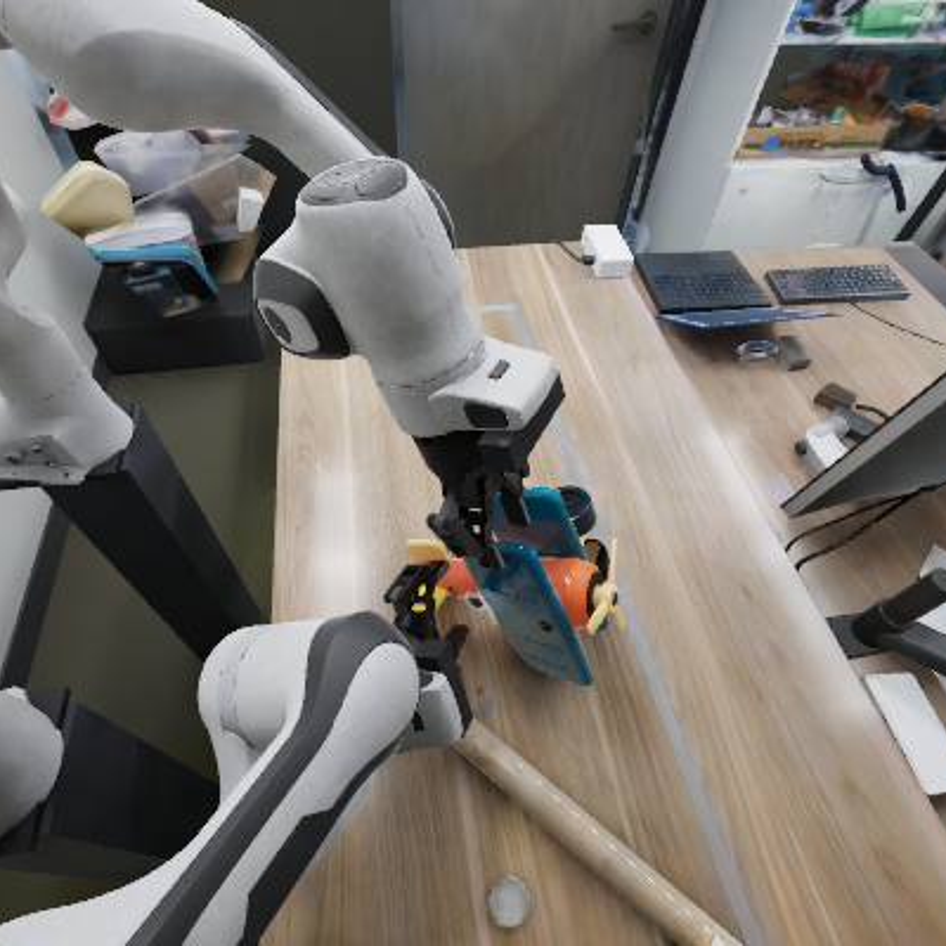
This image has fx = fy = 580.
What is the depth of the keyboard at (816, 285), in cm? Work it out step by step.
Physical span: about 29.9 cm
Endpoints: (771, 289), (900, 280)
Span in pixels = sqrt((900 - 771)^2 + (289 - 280)^2) = 129 px
Depth = focal length * physical span / span in pixels = 580 * 29.9 / 129 = 134.4 cm
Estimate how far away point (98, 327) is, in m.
2.089
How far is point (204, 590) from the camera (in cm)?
125.9
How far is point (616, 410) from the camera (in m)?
1.012
